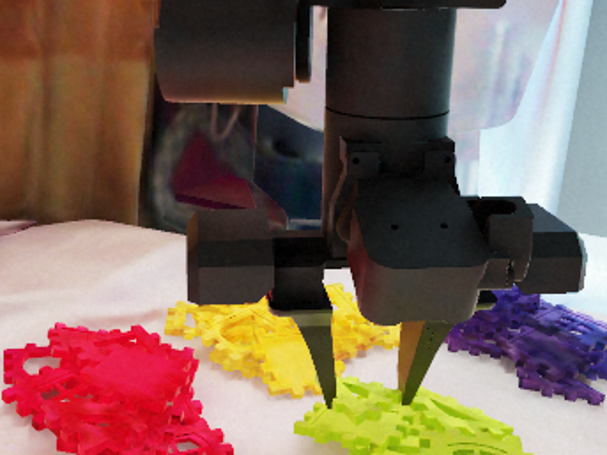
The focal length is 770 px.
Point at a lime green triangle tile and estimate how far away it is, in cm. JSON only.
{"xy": [353, 406], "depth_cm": 37.6}
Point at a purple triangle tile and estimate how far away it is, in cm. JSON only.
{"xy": [584, 393], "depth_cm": 47.9}
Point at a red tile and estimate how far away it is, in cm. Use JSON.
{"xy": [103, 439], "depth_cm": 37.3}
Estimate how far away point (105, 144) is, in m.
0.850
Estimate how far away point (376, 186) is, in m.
0.326
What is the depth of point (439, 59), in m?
0.327
